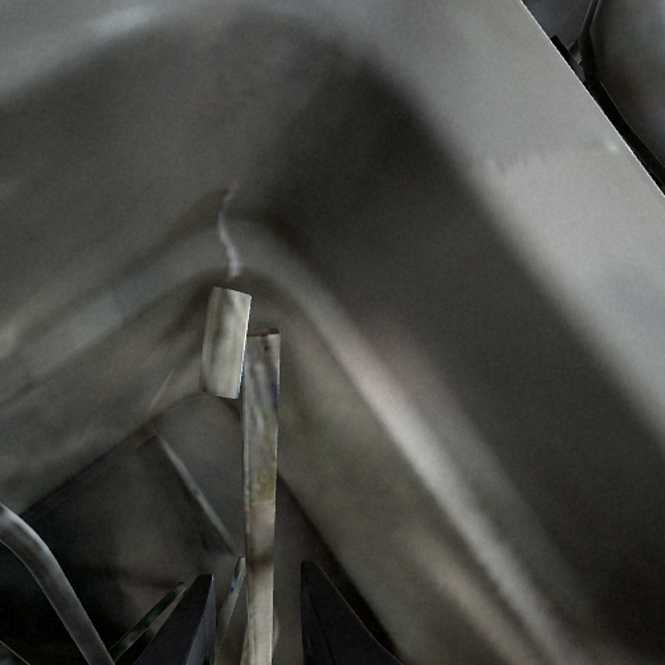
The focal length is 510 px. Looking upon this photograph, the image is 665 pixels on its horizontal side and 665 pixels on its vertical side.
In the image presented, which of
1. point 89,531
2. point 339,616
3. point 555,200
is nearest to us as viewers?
point 555,200

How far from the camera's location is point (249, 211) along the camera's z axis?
0.07m

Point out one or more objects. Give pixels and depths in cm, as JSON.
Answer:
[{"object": "thin flat bar", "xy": [252, 376], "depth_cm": 8.9}]

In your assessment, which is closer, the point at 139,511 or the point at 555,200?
the point at 555,200

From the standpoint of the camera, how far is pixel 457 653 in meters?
0.11

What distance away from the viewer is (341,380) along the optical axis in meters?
0.08

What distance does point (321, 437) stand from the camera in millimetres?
109

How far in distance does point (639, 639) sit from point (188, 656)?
0.194 ft

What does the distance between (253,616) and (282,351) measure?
0.07m

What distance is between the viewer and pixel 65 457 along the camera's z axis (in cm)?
12.5

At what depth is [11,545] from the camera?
0.07 m

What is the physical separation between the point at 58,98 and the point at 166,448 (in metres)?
0.15

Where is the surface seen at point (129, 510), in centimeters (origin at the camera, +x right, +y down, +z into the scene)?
(-7.1, 6.3, 16.5)

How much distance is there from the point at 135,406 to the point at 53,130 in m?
0.10

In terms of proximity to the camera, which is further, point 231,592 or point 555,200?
point 231,592

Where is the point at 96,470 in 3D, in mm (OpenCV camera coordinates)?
(-83, 49, 165)

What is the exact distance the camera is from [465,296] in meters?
0.05

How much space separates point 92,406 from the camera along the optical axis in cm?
9.8
